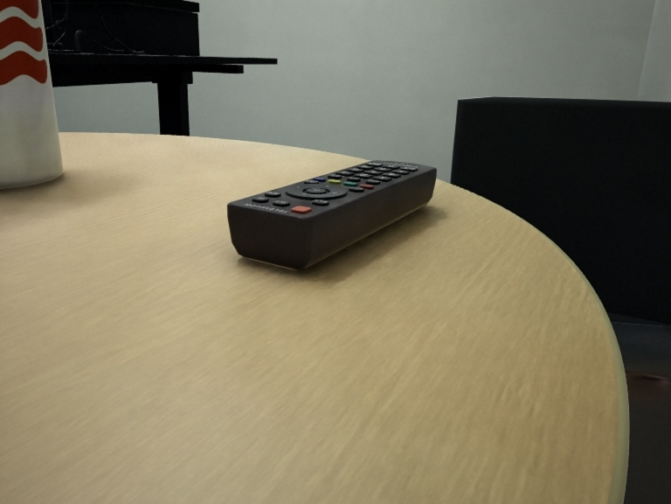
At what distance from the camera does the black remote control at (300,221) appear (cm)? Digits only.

25

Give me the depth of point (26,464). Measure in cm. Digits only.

14

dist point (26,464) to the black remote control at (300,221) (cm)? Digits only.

14

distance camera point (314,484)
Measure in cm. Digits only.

13

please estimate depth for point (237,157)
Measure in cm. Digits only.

54

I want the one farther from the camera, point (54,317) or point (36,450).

point (54,317)

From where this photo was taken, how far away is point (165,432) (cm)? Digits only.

15

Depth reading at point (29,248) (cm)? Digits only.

28

